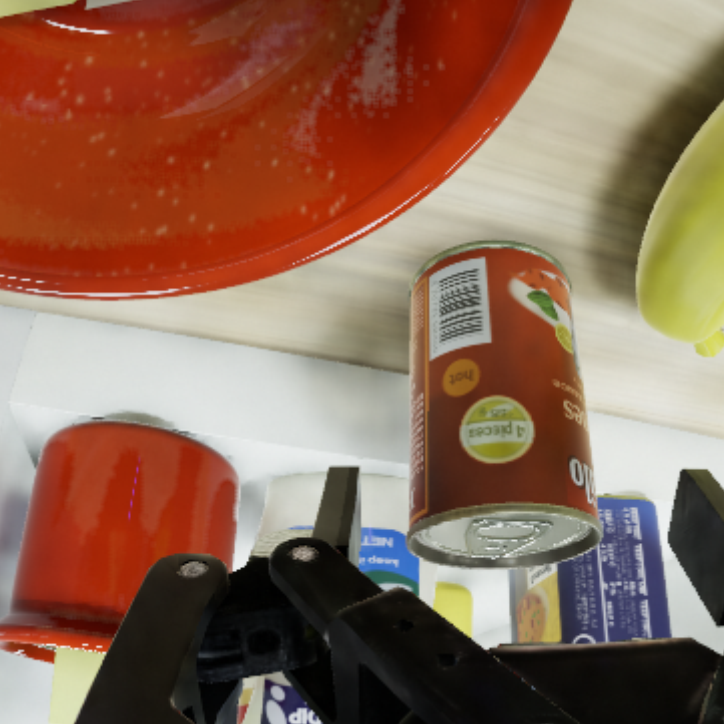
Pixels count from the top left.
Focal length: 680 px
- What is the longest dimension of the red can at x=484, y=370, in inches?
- 3.9 inches
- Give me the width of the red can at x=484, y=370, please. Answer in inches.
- 1.9 inches
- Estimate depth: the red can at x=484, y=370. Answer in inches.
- 6.9 inches
